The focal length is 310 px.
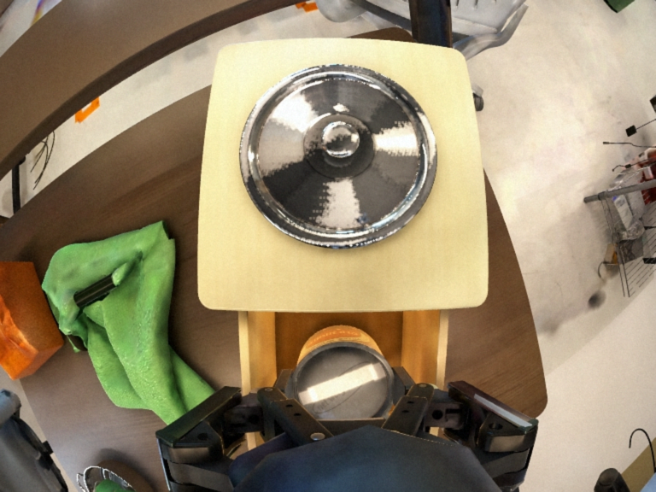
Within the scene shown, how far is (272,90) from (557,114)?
56.09 inches

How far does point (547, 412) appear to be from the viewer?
949mm

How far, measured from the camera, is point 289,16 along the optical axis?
1.003 meters

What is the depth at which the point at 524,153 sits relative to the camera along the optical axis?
0.990m

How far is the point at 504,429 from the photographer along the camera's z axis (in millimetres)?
86

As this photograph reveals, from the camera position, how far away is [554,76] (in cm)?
101.1

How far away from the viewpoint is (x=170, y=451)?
0.080m

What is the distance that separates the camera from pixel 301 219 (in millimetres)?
145

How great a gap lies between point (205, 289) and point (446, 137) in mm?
145

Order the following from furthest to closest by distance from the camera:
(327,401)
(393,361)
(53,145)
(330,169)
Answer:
(53,145)
(393,361)
(327,401)
(330,169)

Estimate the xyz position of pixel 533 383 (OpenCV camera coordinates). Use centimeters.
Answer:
(21.2, 14.2, 24.9)

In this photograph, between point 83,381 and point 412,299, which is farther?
point 83,381

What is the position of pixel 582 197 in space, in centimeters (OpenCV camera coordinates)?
(107.1, -20.3, 98.8)

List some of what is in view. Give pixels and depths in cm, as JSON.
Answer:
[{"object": "wooden drawer box", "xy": [282, 318], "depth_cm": 23.8}, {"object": "steel pot lid", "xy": [361, 159], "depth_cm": 14.3}, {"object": "green cloth", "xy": [134, 352], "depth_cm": 21.8}]

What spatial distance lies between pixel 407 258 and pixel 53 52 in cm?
28.8

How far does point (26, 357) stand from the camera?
0.208 m

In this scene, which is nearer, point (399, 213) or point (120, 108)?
point (399, 213)

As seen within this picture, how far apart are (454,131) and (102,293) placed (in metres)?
0.293
